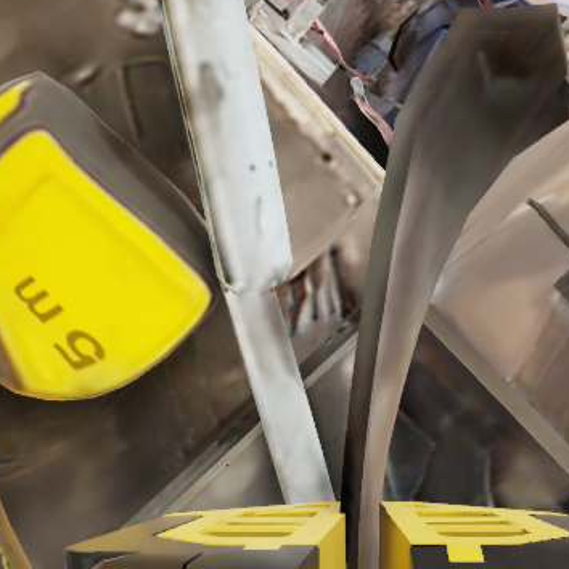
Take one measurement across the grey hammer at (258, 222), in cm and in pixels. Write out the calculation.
Physical size ≈ 2.2 cm
Edge pixels: (209, 233), (285, 217)
Size in the image = √((285 - 209)² + (233 - 217)²) = 78 px
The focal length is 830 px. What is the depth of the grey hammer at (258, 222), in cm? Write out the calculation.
Distance = focal length × physical size / size in the image = 830 × 2.2 / 78 = 23.4 cm
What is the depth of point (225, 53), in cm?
22.0
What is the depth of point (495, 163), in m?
0.133
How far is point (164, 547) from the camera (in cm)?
8.3
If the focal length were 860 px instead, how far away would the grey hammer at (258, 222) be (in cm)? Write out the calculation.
Distance = focal length × physical size / size in the image = 860 × 2.2 / 78 = 24.3 cm
